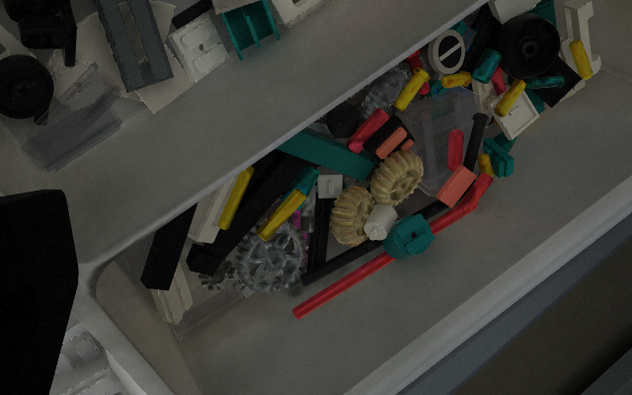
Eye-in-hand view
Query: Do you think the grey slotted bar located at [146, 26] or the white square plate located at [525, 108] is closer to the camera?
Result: grey slotted bar
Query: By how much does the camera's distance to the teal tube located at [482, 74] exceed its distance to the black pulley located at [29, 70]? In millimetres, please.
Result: 50
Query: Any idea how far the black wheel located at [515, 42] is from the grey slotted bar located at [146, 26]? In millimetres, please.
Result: 134
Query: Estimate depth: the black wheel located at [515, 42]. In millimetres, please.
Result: 270
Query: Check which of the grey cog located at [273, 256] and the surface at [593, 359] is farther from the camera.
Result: surface at [593, 359]
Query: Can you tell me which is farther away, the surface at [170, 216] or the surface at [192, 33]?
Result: surface at [192, 33]
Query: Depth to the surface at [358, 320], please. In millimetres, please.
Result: 257
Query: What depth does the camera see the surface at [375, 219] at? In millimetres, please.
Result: 259
